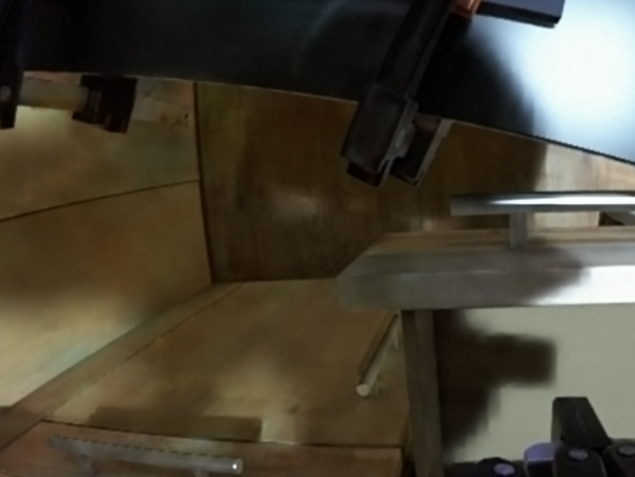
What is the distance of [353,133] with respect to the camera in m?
0.169

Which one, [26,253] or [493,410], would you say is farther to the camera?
[26,253]

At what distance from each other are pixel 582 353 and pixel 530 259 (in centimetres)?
12.7

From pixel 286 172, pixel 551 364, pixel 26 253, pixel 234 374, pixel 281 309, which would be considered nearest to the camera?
pixel 551 364

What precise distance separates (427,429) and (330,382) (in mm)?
261

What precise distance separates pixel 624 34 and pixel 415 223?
2.979 ft

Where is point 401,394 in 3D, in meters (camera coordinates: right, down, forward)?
(0.078, 0.151, 0.486)

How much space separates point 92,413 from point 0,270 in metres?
0.218

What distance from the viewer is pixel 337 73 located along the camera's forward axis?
21.3 cm

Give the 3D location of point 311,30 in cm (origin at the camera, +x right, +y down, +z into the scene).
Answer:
(-0.6, -8.8, 21.3)

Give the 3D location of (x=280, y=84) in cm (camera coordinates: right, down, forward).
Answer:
(-1.8, -6.5, 22.1)

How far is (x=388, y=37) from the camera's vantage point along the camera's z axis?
0.204m

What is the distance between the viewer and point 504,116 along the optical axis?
19.5 centimetres

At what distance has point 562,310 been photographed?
316 mm

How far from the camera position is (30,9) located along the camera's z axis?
0.854ft

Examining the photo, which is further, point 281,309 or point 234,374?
point 281,309

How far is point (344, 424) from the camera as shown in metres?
0.444

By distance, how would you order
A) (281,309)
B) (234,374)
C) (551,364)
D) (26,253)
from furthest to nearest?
(281,309) → (26,253) → (234,374) → (551,364)

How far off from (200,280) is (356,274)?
0.858m

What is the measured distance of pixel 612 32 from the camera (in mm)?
175

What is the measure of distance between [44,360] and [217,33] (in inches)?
22.95

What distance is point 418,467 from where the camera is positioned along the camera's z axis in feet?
0.919
